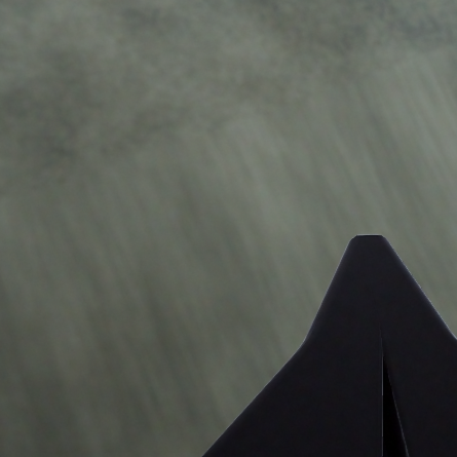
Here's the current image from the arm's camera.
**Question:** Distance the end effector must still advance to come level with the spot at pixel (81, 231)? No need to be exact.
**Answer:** About 12 inches.

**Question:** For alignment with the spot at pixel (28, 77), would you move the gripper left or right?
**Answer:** Left.

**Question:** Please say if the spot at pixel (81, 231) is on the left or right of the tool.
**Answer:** Left.

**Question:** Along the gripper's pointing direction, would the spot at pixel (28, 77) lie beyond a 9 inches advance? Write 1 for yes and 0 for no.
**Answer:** 1

